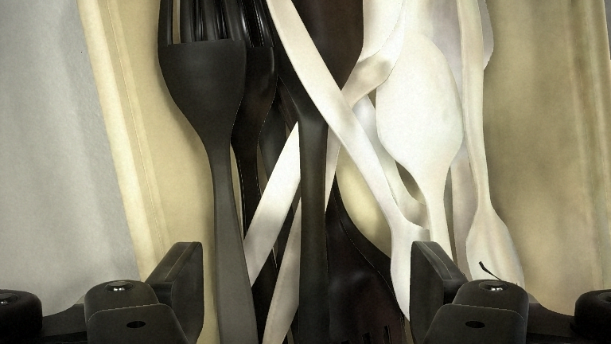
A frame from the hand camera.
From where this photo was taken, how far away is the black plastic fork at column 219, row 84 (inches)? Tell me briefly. Somewhere near 7.9 inches.
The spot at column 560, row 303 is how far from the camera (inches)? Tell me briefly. Depth: 8.8 inches.
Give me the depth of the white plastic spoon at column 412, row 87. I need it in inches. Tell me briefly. That's 8.6 inches.
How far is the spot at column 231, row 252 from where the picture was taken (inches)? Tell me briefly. 8.6 inches, roughly.
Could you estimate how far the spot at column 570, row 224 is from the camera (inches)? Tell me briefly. That's 8.2 inches.
